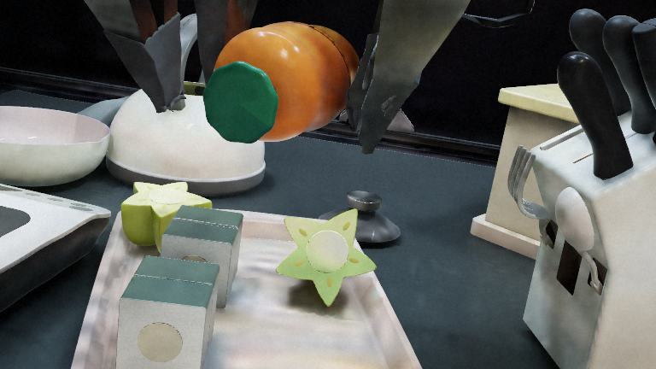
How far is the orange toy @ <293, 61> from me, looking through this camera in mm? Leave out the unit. 207
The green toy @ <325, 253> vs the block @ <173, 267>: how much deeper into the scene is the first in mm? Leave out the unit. 54
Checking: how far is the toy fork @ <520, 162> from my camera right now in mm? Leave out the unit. 362
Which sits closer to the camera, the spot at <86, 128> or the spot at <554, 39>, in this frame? spot at <86, 128>
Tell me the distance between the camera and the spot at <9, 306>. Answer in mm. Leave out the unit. 346
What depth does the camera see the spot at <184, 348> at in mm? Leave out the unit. 296
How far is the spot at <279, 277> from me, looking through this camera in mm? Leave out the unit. 412
